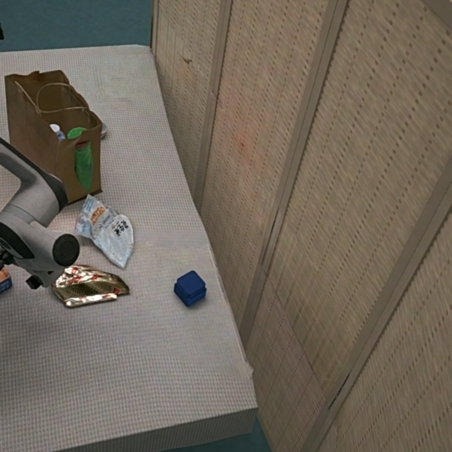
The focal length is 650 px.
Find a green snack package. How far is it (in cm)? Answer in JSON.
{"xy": [83, 178], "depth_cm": 185.8}
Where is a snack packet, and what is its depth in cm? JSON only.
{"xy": [109, 224], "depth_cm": 181.8}
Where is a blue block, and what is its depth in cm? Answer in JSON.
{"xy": [191, 283], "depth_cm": 170.0}
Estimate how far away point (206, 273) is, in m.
1.795
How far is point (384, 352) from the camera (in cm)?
133.8
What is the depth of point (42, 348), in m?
1.594
